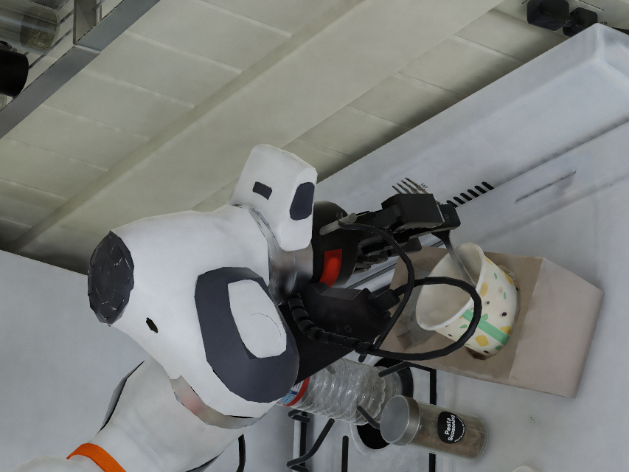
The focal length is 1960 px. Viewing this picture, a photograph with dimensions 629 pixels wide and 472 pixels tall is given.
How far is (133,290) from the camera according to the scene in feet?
4.833

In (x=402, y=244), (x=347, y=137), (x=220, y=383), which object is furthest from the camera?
(x=347, y=137)

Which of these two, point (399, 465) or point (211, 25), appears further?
point (399, 465)

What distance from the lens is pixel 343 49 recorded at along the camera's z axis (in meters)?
1.789

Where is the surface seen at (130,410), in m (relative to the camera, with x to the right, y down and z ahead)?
(-0.144, 0.137, 1.538)

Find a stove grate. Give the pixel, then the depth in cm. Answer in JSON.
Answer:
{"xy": [299, 468], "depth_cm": 210.2}

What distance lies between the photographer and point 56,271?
82.71 inches

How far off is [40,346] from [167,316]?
0.608m

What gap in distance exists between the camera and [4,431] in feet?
6.549

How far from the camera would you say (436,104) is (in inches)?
75.68

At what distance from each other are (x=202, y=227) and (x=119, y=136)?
0.480 metres

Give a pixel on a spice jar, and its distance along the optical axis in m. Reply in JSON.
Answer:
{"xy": [432, 438], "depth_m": 1.760}

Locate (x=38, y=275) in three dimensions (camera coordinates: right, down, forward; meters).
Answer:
(-0.293, 0.042, 2.086)

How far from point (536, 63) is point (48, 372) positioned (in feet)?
2.054

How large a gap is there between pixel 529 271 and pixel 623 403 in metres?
0.138

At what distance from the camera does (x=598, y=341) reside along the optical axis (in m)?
1.705

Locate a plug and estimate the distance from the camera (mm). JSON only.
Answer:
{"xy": [540, 10], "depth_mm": 1715}

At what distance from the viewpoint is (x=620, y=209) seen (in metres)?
1.729

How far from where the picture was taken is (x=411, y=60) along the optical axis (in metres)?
1.807

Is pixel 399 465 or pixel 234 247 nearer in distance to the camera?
pixel 234 247
